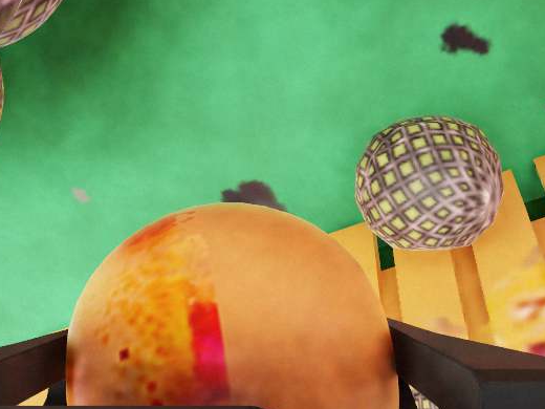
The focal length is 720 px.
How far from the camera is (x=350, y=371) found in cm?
13.5

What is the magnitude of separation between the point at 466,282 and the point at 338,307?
0.257 metres

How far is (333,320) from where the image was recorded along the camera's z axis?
0.137m

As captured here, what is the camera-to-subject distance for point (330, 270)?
14.4 centimetres

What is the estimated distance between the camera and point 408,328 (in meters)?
0.151

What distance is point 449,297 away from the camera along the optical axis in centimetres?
36.8

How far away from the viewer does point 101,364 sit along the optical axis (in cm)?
13.5

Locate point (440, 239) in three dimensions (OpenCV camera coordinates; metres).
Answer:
(0.082, 0.017, 0.350)

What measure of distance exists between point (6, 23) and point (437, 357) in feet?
0.509

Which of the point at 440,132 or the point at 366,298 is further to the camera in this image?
the point at 440,132

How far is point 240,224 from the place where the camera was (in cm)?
14.8

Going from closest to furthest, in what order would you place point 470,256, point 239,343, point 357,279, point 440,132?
point 239,343 → point 357,279 → point 440,132 → point 470,256

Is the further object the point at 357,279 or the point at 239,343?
the point at 357,279

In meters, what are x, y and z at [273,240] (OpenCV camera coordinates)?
(0.000, 0.007, 0.144)

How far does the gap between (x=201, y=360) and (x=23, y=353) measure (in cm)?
3.6

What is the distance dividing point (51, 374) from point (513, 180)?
1.024 feet

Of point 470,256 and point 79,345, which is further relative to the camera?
point 470,256

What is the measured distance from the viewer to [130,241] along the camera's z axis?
0.156 m

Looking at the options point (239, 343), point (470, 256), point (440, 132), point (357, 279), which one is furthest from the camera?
point (470, 256)

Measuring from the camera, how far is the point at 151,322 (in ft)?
0.437

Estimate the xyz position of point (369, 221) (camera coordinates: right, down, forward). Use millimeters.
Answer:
(50, 9, 368)

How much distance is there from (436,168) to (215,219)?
0.687 ft

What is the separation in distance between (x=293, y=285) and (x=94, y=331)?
0.040 meters
